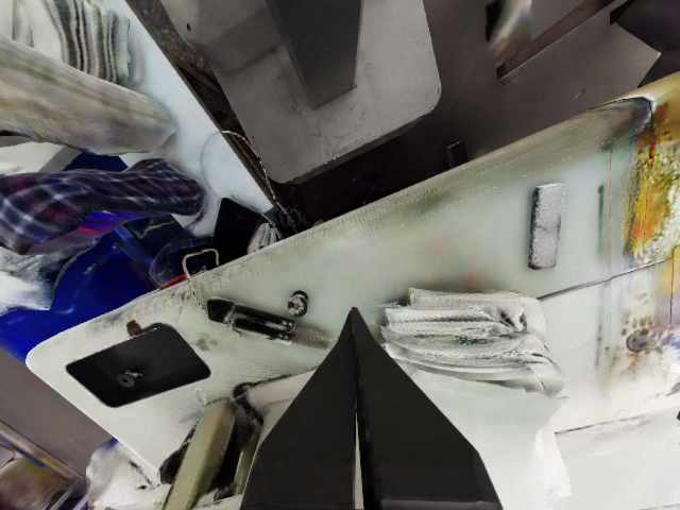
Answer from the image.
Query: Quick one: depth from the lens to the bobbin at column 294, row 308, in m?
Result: From the lens, the bobbin at column 294, row 308 is about 0.152 metres away.
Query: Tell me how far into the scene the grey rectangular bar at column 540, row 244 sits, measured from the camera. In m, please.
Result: The distance between the lens and the grey rectangular bar at column 540, row 244 is 0.134 metres.
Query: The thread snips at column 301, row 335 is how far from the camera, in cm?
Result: In camera coordinates, the thread snips at column 301, row 335 has a depth of 16.5 centimetres.
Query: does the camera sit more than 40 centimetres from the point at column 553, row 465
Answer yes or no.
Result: no
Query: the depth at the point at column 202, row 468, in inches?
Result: The distance from the camera to the point at column 202, row 468 is 6.3 inches.
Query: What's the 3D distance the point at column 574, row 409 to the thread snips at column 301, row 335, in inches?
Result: Taking depth into account, the point at column 574, row 409 and the thread snips at column 301, row 335 are 10.9 inches apart.
